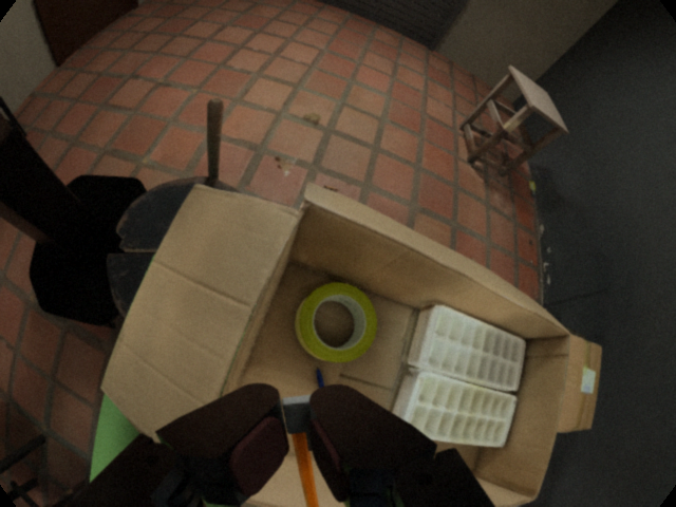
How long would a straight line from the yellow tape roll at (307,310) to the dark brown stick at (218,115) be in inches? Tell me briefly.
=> Close to 10.6 in.
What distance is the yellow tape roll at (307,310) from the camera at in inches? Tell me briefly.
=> Around 14.6 in.
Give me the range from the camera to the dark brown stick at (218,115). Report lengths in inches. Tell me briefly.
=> 11.0 in or so.
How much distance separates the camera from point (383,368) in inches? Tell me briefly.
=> Approximately 16.6 in.
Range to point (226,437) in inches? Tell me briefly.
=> 3.1 in.
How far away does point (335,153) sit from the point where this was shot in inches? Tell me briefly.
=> Close to 55.0 in.
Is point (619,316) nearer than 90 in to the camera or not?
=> Yes.
